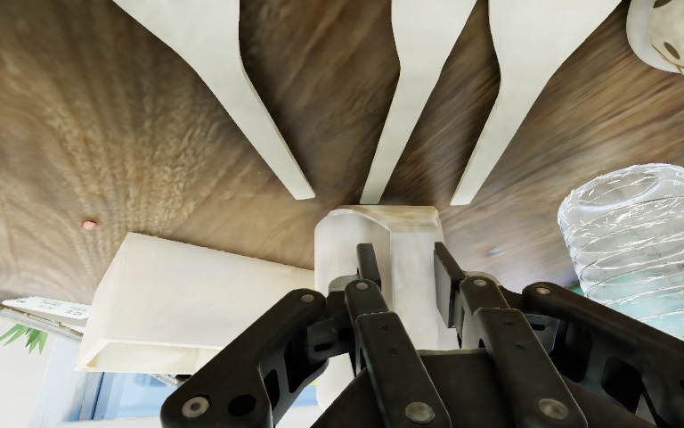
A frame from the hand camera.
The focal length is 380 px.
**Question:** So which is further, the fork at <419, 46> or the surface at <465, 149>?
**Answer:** surface at <465, 149>

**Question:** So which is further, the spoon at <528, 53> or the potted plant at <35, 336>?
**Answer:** potted plant

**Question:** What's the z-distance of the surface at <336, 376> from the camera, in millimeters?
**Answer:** 173

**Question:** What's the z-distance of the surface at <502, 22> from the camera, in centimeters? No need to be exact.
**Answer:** 11

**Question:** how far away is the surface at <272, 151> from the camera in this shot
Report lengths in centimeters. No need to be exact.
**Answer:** 15

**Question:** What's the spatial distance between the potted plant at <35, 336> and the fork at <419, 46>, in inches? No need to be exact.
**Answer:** 48

